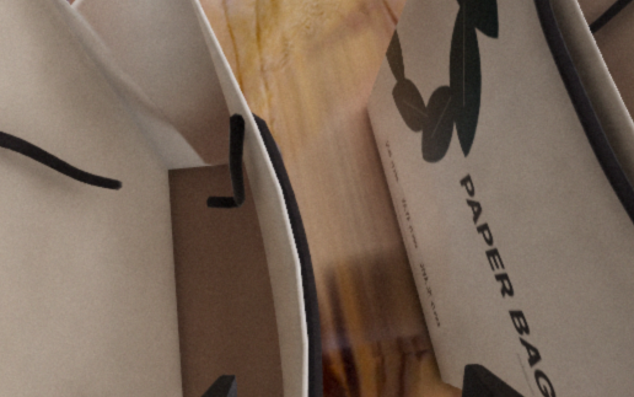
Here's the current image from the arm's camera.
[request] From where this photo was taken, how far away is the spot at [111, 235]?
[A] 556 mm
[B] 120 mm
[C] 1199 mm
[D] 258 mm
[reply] [D] 258 mm
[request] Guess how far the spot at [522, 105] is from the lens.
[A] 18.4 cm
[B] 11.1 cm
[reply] [A] 18.4 cm
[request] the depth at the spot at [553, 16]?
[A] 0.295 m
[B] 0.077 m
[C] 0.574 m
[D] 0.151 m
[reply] [D] 0.151 m
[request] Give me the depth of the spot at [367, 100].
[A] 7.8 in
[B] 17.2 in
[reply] [B] 17.2 in
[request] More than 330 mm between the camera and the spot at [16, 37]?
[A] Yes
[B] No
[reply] [B] No
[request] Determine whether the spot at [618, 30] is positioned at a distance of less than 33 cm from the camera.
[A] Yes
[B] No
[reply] [A] Yes
